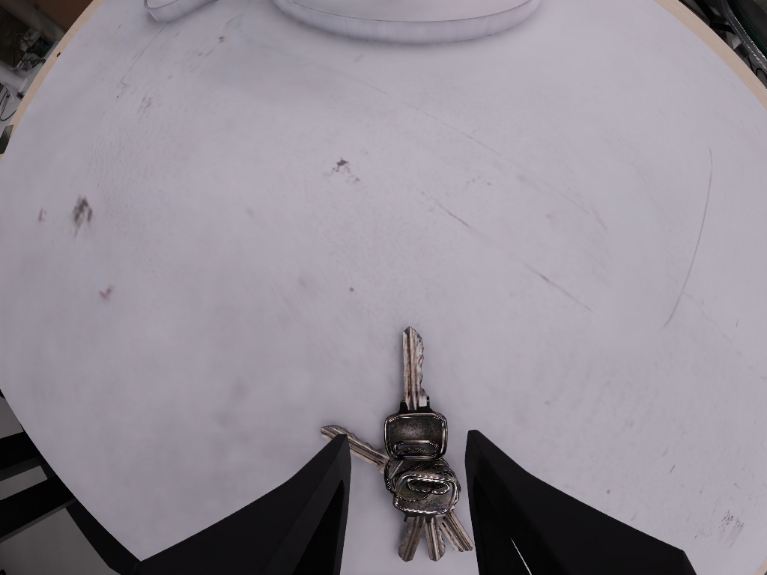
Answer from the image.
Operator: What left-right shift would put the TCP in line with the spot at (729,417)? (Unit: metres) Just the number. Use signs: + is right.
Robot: +0.190
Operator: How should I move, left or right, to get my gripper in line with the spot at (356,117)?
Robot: left
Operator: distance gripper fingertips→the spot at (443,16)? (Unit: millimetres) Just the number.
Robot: 175
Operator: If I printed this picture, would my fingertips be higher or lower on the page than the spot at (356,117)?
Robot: lower
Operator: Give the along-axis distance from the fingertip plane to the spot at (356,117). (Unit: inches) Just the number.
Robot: 2.7
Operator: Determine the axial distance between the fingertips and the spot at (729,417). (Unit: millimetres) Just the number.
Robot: 16
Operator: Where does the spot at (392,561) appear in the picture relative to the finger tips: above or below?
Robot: below
